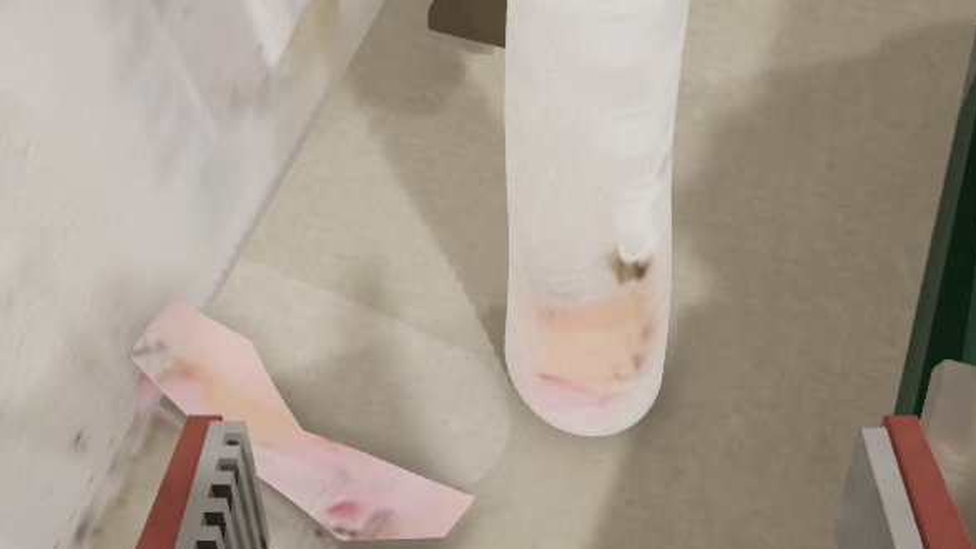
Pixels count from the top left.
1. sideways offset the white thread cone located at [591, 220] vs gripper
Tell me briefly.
From here, 0.012 m to the right.
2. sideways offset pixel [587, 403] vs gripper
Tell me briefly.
From here, 0.015 m to the right.
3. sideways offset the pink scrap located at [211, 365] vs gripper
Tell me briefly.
From here, 0.106 m to the left.
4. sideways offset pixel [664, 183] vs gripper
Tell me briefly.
From here, 0.031 m to the right.
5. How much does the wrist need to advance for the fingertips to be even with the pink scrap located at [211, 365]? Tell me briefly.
About 0.206 m along the axis.
